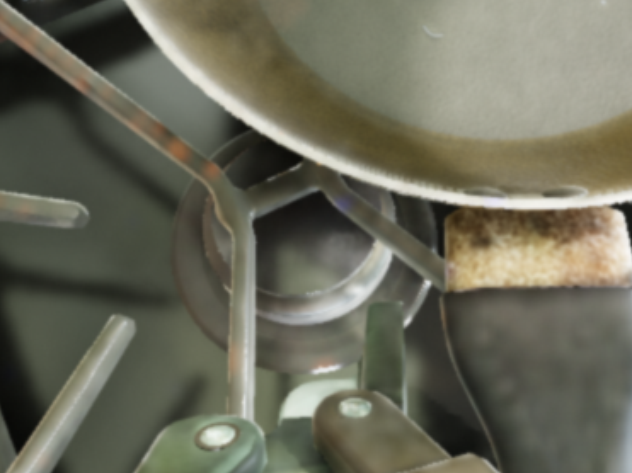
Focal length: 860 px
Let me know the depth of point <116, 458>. 0.254 m.
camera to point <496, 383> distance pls 0.158 m.
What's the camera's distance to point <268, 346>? 0.259 m.
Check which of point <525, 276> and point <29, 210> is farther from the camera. Point <29, 210>.
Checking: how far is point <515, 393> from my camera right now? 0.157 m.
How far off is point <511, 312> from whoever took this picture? 0.166 m.
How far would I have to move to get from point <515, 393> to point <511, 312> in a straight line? 0.017 m.
